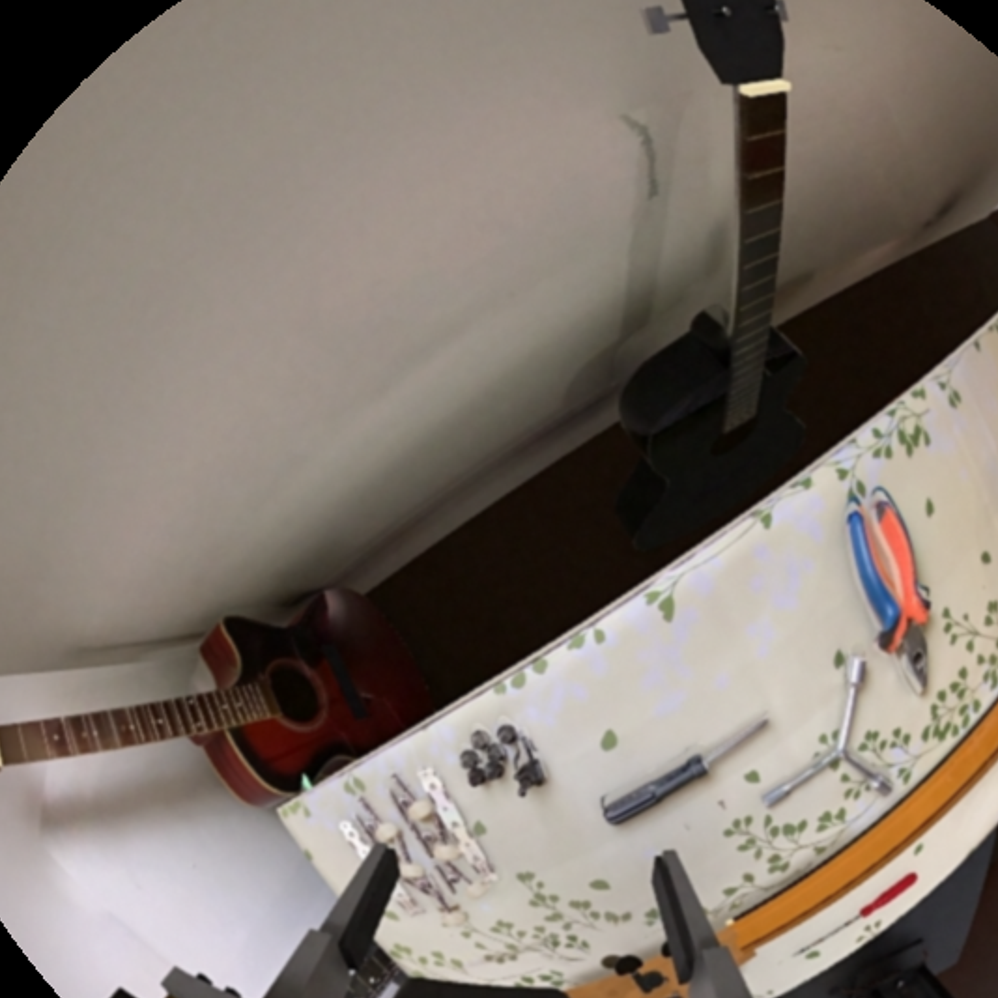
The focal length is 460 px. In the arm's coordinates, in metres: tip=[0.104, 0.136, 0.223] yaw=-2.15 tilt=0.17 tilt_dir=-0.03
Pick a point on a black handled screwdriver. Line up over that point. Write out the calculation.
Black handled screwdriver: at (653, 791)
Going straight down, the gripper lands at: (564, 718)
Offset right in the image ≈ 0.063 m
Offset up in the image ≈ -0.050 m
Image right, in the arm's axes = (cos(yaw), sin(yaw)) = (cos(-2.15), sin(-2.15)) = (-0.547, -0.837)
Image up, in the arm's axes = (-sin(yaw), cos(yaw)) = (0.837, -0.547)
Move = offset right · image right + offset up · image up = 0.063 · (-0.547, -0.837) + (-0.050) · (0.837, -0.547) = (-0.076, -0.025) m
Target = tip + move = (0.104, 0.136) + (-0.076, -0.025) = (0.028, 0.111) m
Length of the move = √((-0.076)² + (-0.025)²) = 0.080 m
Lined up before moving (within 0.02 m)? 0.080 ≥ 0.02, so no
